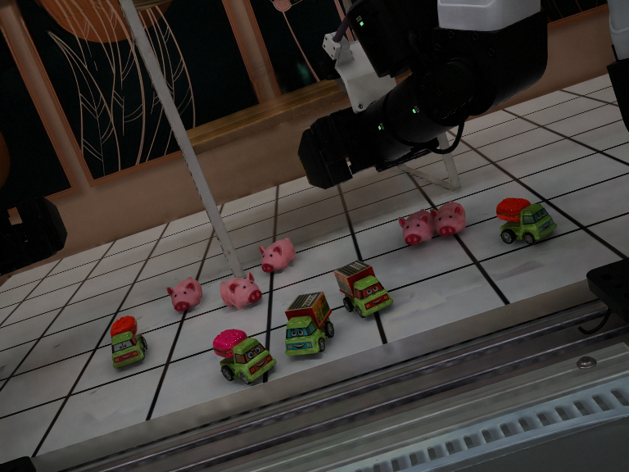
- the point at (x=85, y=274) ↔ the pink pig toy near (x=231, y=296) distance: 44.3cm.
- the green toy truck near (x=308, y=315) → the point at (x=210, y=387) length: 10.1cm.
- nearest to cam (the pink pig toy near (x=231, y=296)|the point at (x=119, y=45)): The pink pig toy near (x=231, y=296).
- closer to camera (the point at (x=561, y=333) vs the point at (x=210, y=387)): The point at (x=561, y=333).
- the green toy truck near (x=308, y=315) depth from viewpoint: 58.9cm.
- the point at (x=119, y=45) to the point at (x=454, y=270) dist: 75.6cm.
